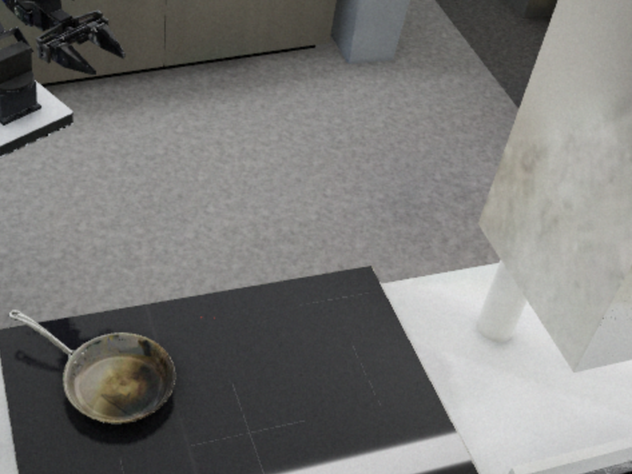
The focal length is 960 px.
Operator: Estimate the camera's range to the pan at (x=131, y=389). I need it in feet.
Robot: Roughly 5.9 ft
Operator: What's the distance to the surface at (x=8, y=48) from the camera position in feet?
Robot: Roughly 6.4 ft
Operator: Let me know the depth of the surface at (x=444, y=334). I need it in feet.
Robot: Roughly 6.6 ft
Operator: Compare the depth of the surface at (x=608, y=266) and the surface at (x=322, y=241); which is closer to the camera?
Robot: The surface at (x=608, y=266)
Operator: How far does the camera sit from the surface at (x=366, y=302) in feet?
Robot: Roughly 6.7 ft
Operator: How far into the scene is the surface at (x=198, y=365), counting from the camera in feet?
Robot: Roughly 6.1 ft
